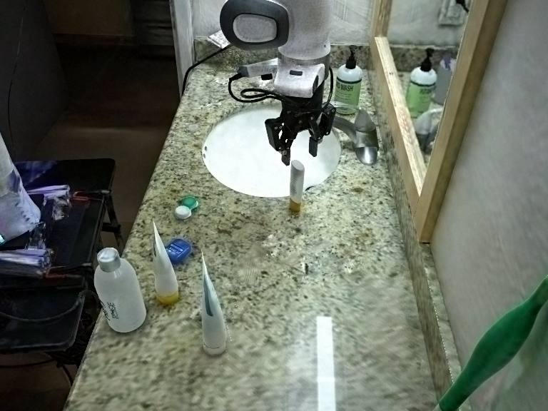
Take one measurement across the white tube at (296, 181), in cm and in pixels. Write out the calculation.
Real size ~ 9.1 cm
Edge pixels: (295, 202), (298, 160)
Size in pixels = sqrt((298 - 295)**2 + (202 - 160)**2) = 42 px
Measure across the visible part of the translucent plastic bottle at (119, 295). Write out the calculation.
Real size ~ 6.2 cm
Edge pixels: (100, 302), (140, 289)
Size in pixels = sqrt((140 - 100)**2 + (302 - 289)**2) = 42 px
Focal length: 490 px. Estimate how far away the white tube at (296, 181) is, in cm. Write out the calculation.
Depth = focal length * real size / size in pixels = 490 * 9.1 / 42 = 106.2 cm
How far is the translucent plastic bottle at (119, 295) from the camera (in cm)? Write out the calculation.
Depth = focal length * real size / size in pixels = 490 * 6.2 / 42 = 72.3 cm
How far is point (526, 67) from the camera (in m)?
0.542
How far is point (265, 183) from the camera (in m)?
1.347
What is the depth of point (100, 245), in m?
1.344
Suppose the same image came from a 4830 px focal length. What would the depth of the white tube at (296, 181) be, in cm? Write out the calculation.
Depth = focal length * real size / size in pixels = 4830 * 9.1 / 42 = 1046.5 cm
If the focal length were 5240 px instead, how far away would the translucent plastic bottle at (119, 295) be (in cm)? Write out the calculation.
Depth = focal length * real size / size in pixels = 5240 * 6.2 / 42 = 773.5 cm
